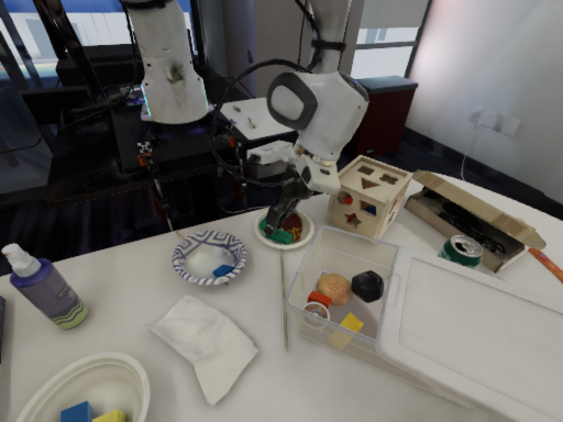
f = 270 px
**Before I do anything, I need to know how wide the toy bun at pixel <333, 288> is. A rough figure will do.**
Something like 7 centimeters.

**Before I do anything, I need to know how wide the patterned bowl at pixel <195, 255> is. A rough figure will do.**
Something like 15 centimeters.

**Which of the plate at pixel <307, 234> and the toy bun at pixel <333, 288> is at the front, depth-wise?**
Going with the toy bun.

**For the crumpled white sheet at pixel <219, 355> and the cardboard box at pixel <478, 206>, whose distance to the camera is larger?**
Looks like the cardboard box.

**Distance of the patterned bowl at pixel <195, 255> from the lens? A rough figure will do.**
About 60 centimeters.

